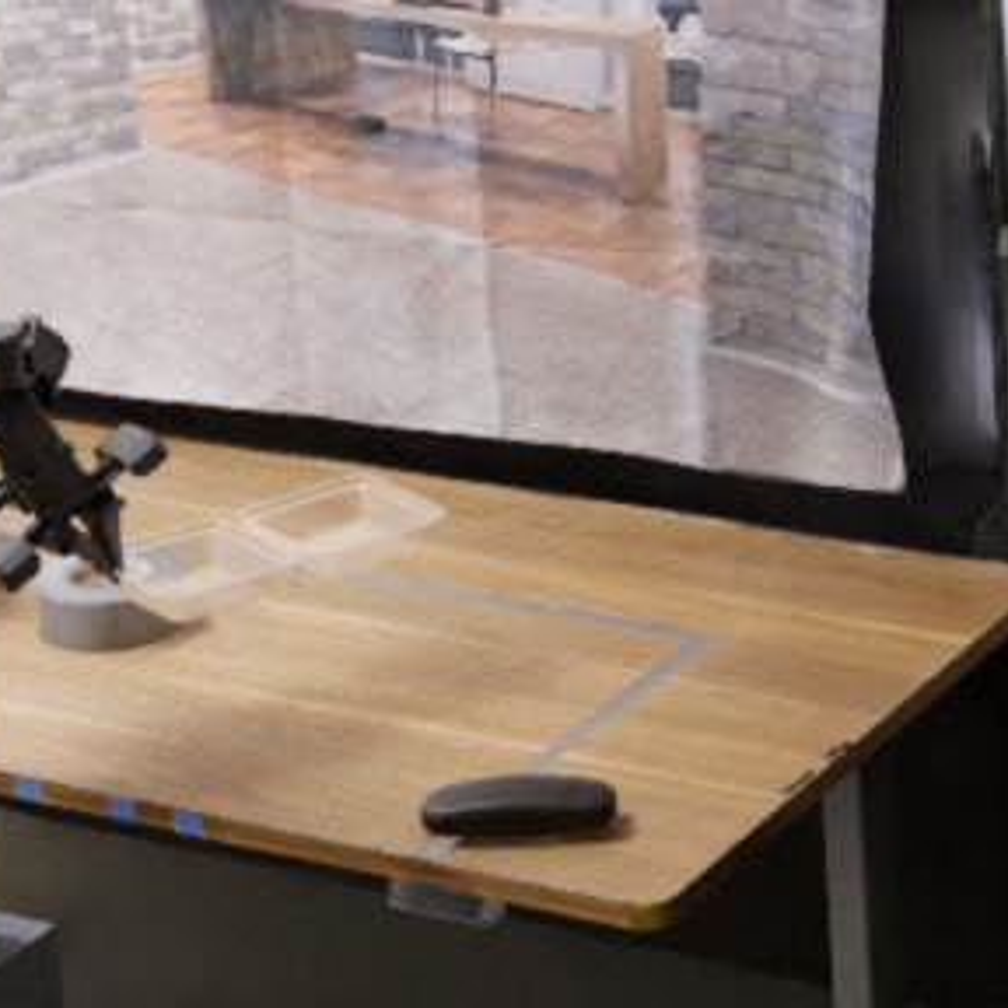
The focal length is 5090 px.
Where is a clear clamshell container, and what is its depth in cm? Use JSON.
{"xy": [155, 568], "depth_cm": 444.9}
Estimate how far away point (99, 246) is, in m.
5.05
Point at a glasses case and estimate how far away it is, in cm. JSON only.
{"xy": [470, 799], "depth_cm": 420.8}
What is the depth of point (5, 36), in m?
5.03
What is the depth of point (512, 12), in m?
4.70
